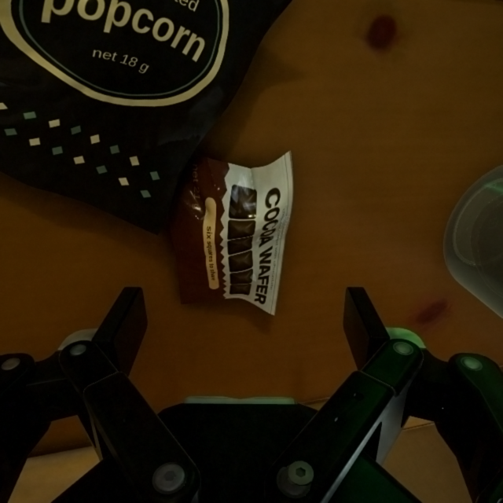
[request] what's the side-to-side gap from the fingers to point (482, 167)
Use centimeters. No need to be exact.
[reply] Just about 17 cm right.
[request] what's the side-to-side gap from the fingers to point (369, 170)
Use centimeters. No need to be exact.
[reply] Just about 8 cm right.
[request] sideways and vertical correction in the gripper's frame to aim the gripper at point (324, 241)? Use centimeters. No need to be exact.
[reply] It's 6 cm right and 2 cm down in the gripper's frame.
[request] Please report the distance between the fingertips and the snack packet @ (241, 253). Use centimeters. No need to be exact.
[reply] 4 cm.
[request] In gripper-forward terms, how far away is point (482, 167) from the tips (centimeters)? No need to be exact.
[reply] I'd say 13 cm.
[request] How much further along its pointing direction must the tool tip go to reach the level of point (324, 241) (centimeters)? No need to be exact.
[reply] 10 cm ahead.
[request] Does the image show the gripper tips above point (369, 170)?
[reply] No.
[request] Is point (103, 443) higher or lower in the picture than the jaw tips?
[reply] In the picture, point (103, 443) appears lower than the jaw tips.
